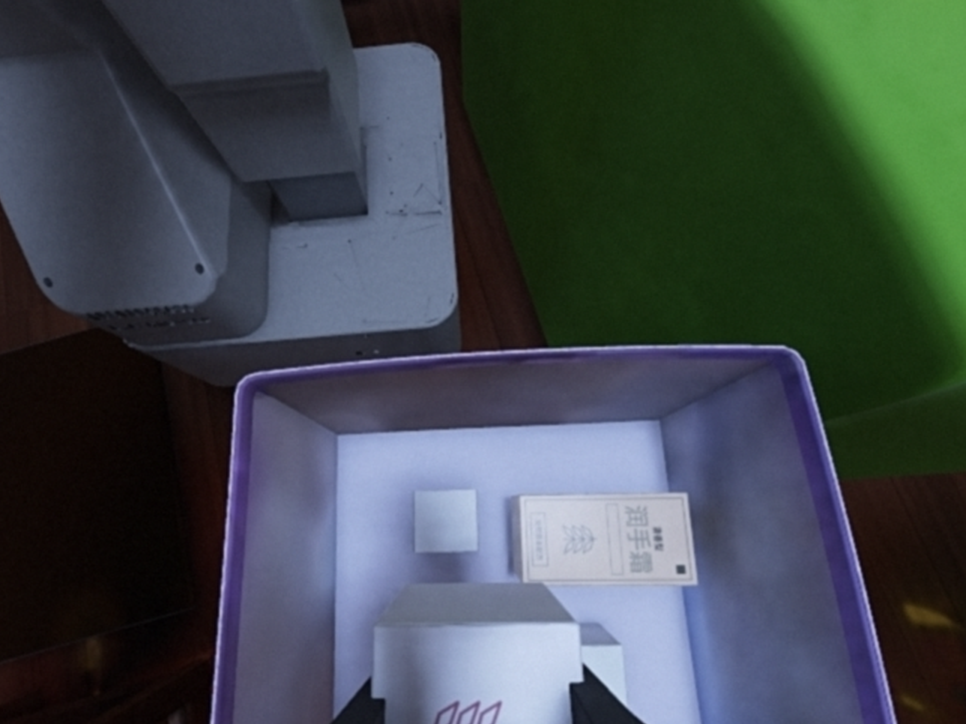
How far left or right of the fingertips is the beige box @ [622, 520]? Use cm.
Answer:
8.6 right
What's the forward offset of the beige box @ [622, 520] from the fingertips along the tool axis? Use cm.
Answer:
13.0
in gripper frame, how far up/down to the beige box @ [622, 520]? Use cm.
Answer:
2.8 down
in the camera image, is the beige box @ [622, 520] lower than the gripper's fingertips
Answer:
no
